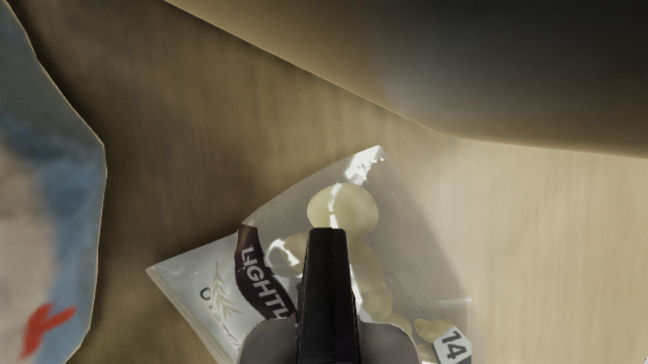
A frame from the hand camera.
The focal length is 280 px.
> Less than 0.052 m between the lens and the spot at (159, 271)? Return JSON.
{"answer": false}
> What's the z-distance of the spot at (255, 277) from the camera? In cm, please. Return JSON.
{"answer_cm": 8.2}
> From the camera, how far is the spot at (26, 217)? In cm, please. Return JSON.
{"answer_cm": 6.8}
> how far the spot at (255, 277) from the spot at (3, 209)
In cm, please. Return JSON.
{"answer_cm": 6.0}
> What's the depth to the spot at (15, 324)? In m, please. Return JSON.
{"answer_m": 0.070}
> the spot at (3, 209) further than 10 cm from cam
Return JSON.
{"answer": false}
